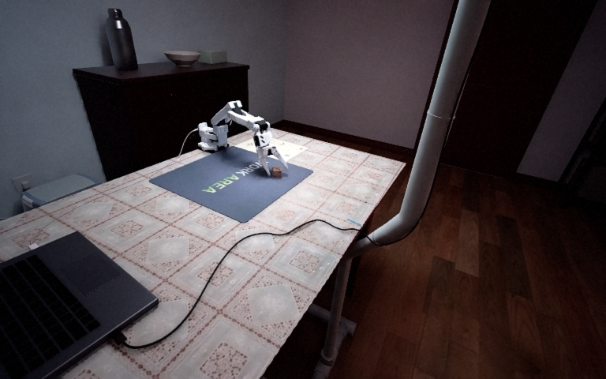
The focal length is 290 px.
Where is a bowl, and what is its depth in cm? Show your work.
Location: (181, 61)
Edges: (167, 57), (197, 59)
Apparent size = √((197 − 167)² + (59 − 57)²) = 30 px
True size ≈ 19.3 cm
Distance from the camera = focal length × true size ÷ apparent size = 290 × 19.3 ÷ 30 = 186.6 cm
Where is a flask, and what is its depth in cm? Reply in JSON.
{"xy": [120, 35], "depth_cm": 162.5}
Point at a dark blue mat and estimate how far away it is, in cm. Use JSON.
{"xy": [233, 189], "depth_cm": 91.8}
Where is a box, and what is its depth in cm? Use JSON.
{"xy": [214, 58], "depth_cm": 221.6}
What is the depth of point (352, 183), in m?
1.014
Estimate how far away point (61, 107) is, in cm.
167.9
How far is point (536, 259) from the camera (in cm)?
189.2
